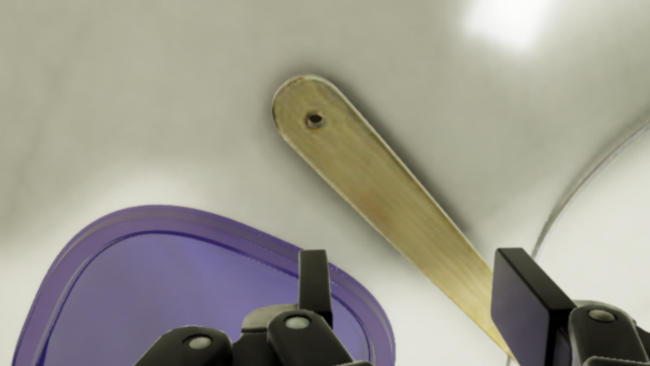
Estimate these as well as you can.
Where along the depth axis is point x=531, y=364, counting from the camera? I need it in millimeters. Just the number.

140

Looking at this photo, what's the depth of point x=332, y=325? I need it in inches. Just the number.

5.0

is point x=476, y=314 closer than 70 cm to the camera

yes

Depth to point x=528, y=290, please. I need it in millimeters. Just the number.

141

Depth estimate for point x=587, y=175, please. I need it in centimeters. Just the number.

25.6

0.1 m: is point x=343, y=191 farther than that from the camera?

yes

